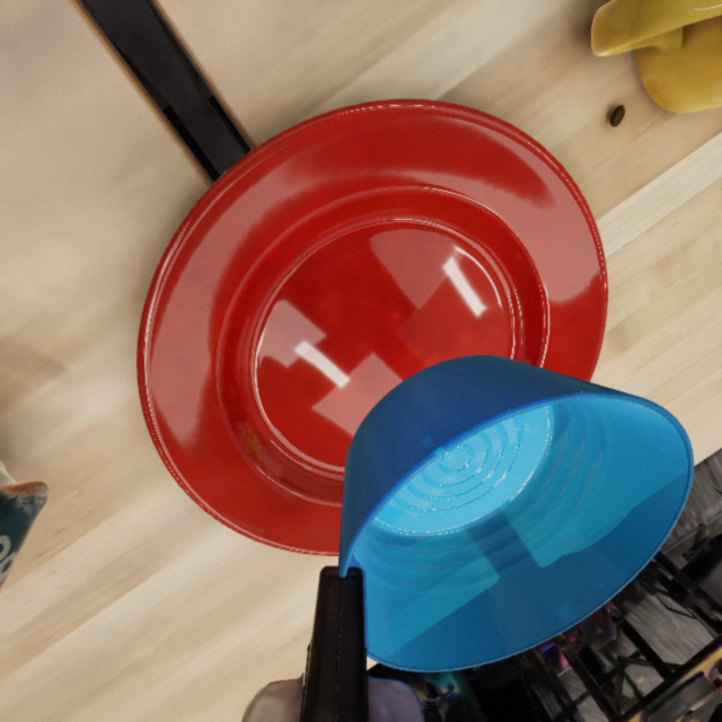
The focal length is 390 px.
Judge whether the blue bowl located at (520,477) lies more than 9 cm away from the camera.
yes

At what distance from the camera does pixel (59,85) appear? Answer in centimeters.
14.8 cm

Which is further off, pixel (100,183) or pixel (521,243)?
pixel (521,243)

What's the depth to pixel (380,683)? Answer in centimeters.
8.5 cm

